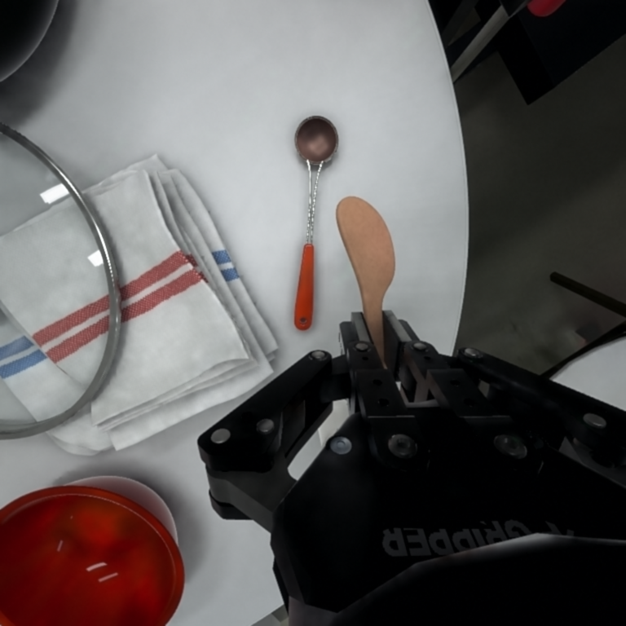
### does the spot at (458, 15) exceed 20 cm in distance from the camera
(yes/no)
Yes

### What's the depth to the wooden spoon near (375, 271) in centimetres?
Approximately 15.4 cm

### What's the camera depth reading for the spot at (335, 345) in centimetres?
Approximately 27.7 cm

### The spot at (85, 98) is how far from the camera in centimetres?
Approximately 23.4 cm

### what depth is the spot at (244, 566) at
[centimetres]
Approximately 31.4 cm

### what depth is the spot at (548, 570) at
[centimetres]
Approximately 3.3 cm

